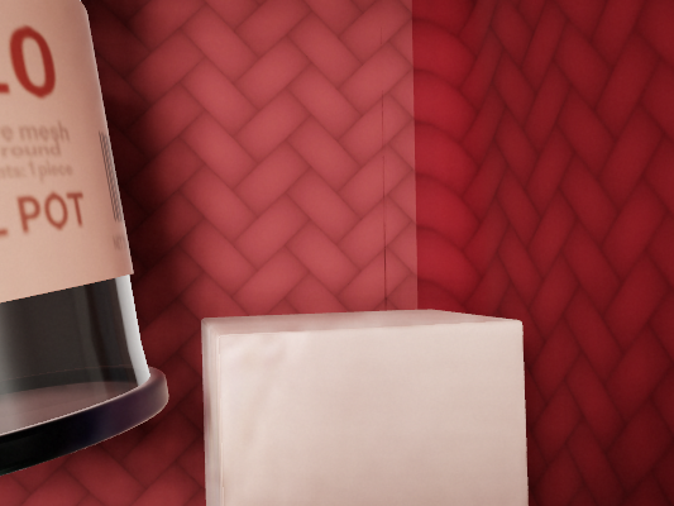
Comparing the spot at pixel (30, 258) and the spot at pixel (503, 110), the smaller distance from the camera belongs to the spot at pixel (30, 258).
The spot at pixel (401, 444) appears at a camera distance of 16.3 cm.
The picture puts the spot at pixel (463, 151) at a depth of 21.6 cm.
